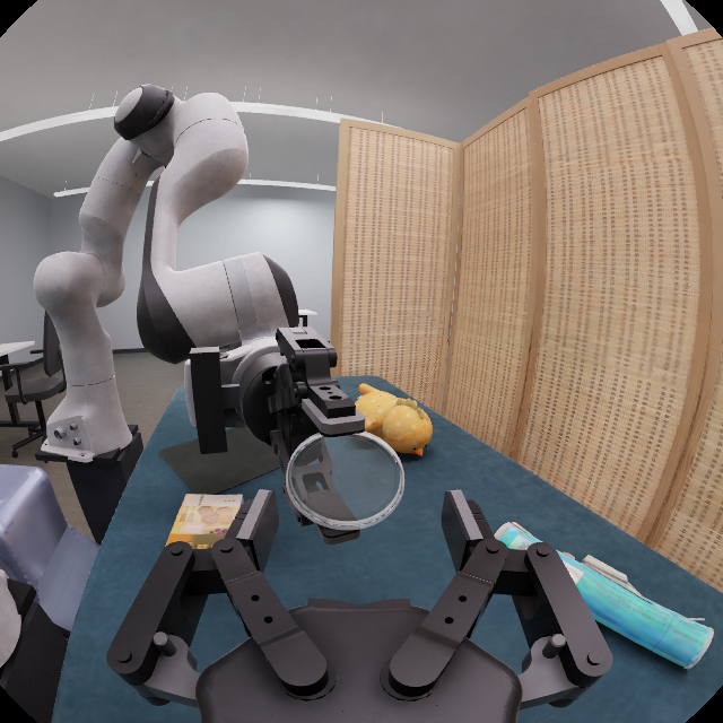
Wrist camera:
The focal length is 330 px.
camera distance the spot at (85, 267) minus the blue roll at (602, 602)	21cm
camera distance the spot at (442, 491) minus the spot at (225, 318)	18cm
camera distance the spot at (592, 155) minus the spot at (558, 583)	49cm
